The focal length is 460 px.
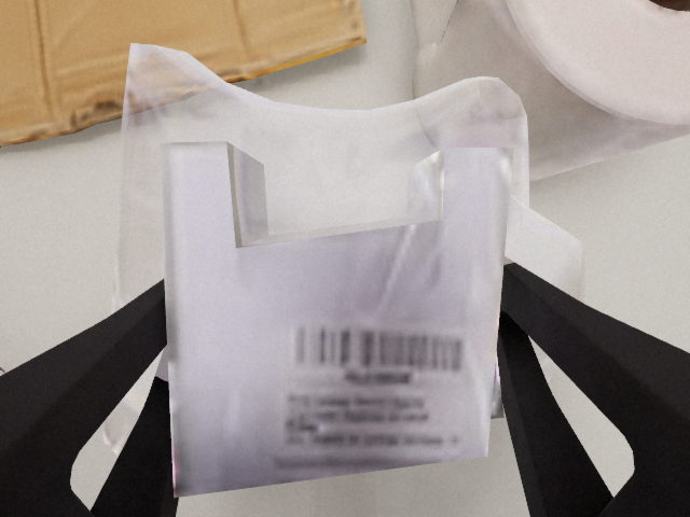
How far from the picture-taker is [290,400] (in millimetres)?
95

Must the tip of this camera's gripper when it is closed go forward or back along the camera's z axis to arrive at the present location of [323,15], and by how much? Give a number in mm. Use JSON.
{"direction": "forward", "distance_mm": 34}

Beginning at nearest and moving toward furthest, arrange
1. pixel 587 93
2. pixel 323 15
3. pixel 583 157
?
1. pixel 587 93
2. pixel 583 157
3. pixel 323 15

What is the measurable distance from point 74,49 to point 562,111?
0.508 ft

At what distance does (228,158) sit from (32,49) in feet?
0.39

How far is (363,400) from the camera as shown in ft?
0.31

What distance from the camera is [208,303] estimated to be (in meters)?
0.09

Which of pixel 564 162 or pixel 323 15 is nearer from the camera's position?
pixel 564 162

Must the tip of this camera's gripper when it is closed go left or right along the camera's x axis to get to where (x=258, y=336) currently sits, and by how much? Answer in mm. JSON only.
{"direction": "left", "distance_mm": 18}

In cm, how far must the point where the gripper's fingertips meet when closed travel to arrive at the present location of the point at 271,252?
3.1

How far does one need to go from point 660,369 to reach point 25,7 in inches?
8.09

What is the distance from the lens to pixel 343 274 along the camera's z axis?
0.306 ft

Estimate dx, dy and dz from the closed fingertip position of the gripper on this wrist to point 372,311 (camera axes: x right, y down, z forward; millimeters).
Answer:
(6, 6, -25)

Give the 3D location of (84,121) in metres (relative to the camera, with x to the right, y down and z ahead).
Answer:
(-0.088, -0.046, 0.156)

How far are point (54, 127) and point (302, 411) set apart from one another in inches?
5.20

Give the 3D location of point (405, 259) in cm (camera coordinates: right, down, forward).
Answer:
(1.2, 0.0, 9.3)

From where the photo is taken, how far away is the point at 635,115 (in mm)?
86

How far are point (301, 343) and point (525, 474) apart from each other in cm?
5.6

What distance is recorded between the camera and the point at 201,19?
15.4 cm

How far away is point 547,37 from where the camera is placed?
0.280 feet

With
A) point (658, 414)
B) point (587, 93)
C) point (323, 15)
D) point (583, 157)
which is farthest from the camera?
point (323, 15)

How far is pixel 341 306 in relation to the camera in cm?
9.4

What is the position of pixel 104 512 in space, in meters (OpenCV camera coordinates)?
(-0.047, 0.050, 0.090)

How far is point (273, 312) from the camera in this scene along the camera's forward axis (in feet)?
0.31

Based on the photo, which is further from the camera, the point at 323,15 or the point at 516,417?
the point at 323,15

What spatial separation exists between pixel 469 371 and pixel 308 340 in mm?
34

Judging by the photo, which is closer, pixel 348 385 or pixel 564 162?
pixel 348 385
